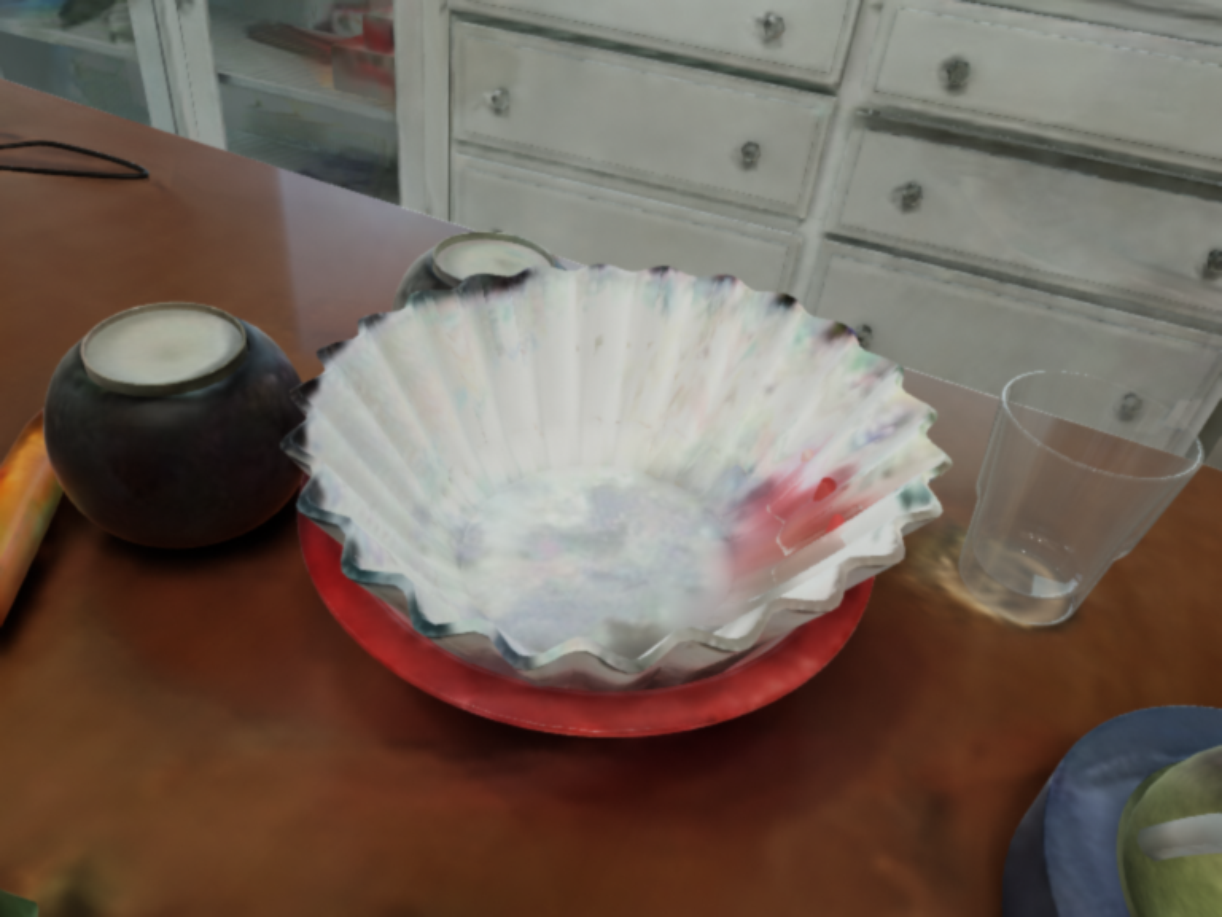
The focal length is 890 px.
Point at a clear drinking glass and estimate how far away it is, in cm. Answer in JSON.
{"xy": [1119, 468], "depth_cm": 26.4}
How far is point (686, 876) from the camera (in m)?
0.198
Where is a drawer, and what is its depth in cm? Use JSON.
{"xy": [583, 109], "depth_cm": 149.0}
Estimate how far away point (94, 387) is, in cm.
22.6
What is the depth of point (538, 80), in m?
1.486
